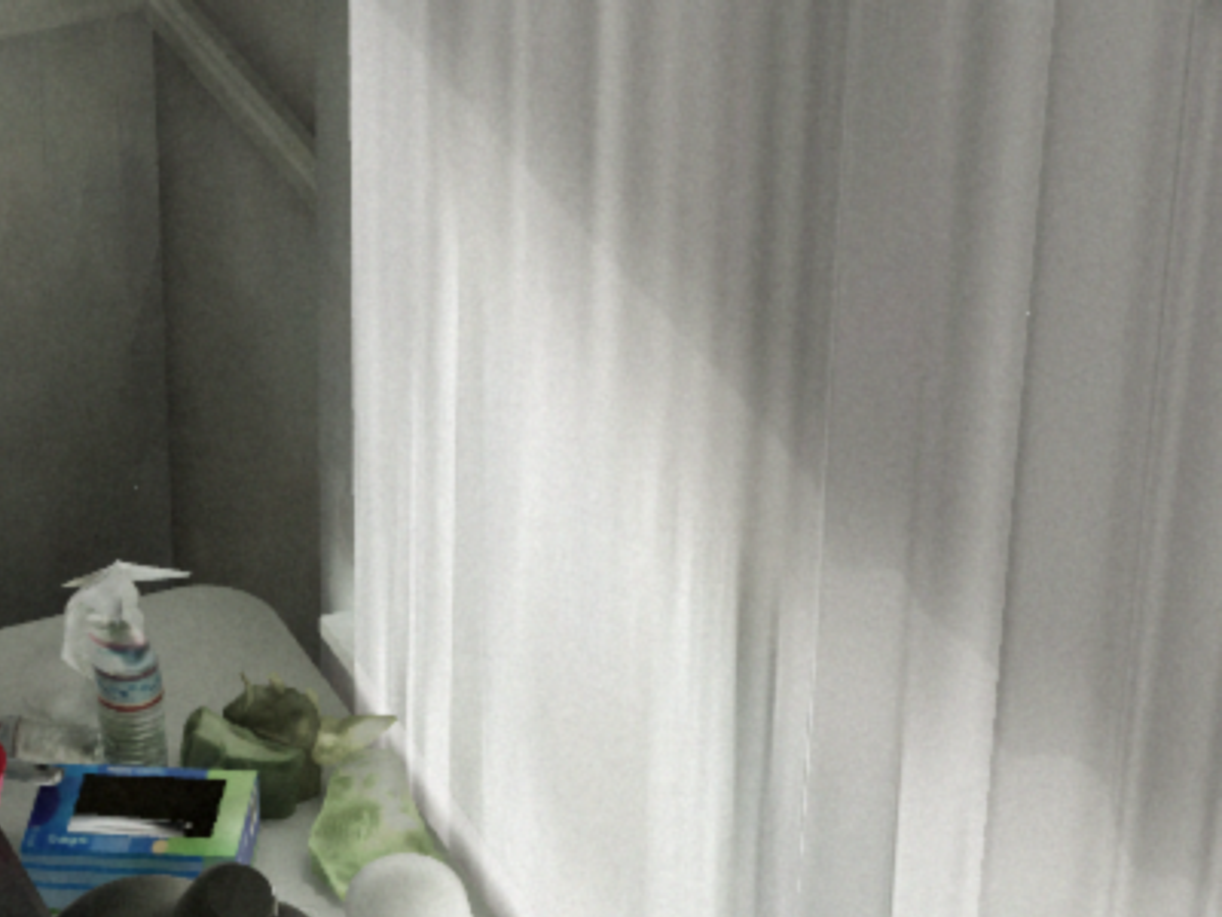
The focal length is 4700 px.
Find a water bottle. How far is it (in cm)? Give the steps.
Pixel: (126, 732)
Opposite edges: (98, 700), (164, 689)
Span in pixels = sqrt((164 - 98)^2 + (700 - 689)^2) = 67 px
Real span ≈ 6.2 cm
Distance from the camera = focal length * real span / span in pixels = 4700 * 6.2 / 67 = 434.9 cm
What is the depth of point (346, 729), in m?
4.331
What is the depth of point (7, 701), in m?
4.500
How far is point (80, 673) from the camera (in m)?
4.513
